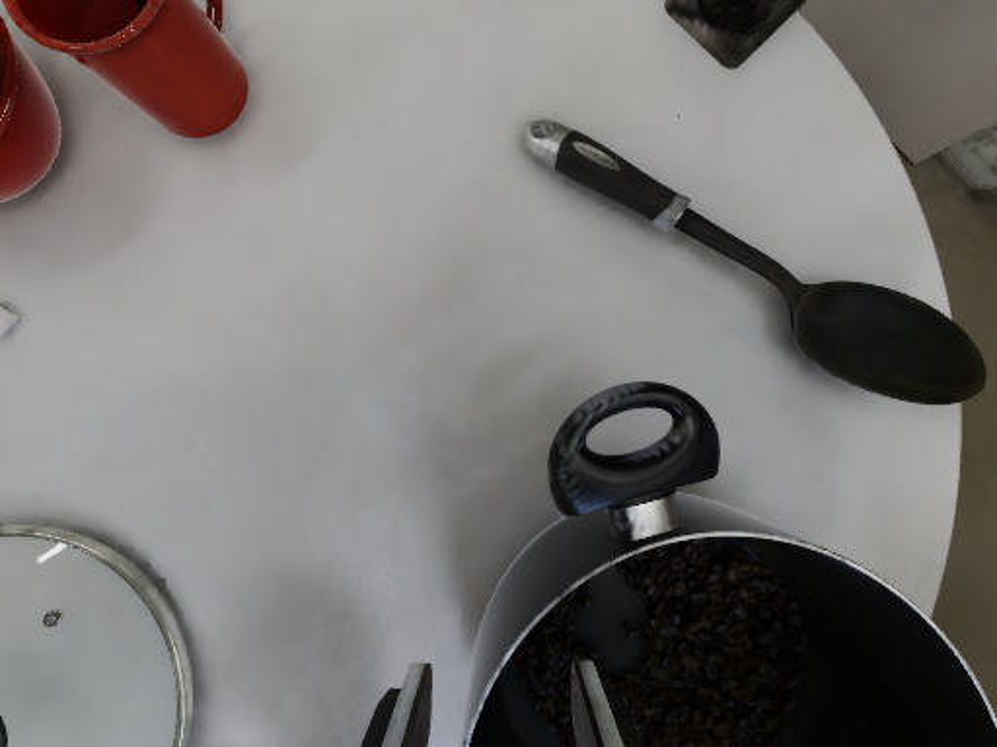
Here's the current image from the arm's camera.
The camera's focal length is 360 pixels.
L/R of the beans at pixel [756, 732] w.r.t. gripper	right
axial distance tip to the black pot at pixel [875, 656] (centimeters)	9.2
end effector approach distance the beans at pixel [756, 732] (centimeters)	13.6
the black pot at pixel [875, 656] side relative to gripper (left/right)	right
the black cooking spoon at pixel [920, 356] offset from gripper (L/R) (centimeters; positive means right)	28.6
the spot at [713, 177] L/R of the gripper	right
the spot at [935, 714] lateral position vs fingertips (centimeters; positive means right)	21.9
EE-frame delta to the spot at [495, 304] (centimeters; use signs: + is right and down and forward)	[-0.4, -16.2, 14.3]
